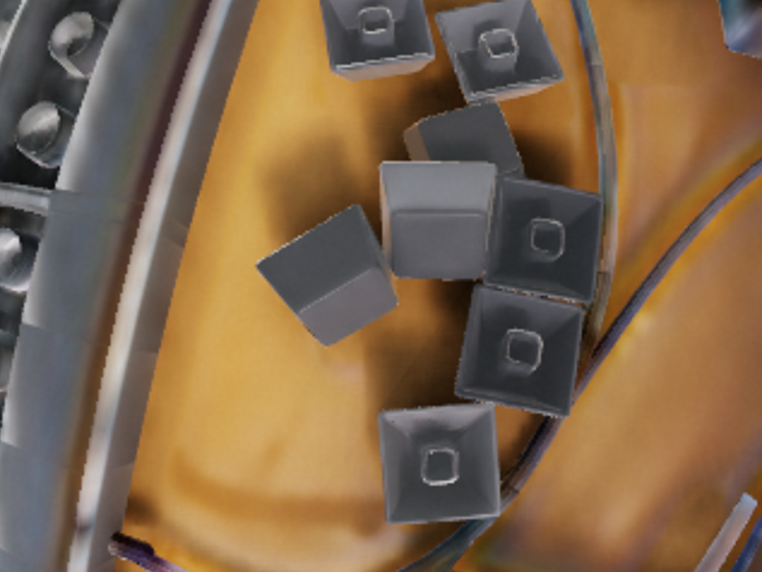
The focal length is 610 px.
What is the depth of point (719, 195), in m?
0.093
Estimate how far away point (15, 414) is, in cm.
9.0
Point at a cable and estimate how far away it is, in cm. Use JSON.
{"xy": [575, 1], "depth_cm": 9.8}
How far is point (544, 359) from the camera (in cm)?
9.6
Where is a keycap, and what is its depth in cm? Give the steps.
Position in the image: (417, 484)
Endpoints: (382, 468), (497, 458)
Size in the image = √((497 − 382)² + (468 − 458)²) = 115 px
Real size ≈ 1.8 cm
Depth = focal length × real size ÷ size in the image = 610 × 1.8 ÷ 115 = 9.5 cm
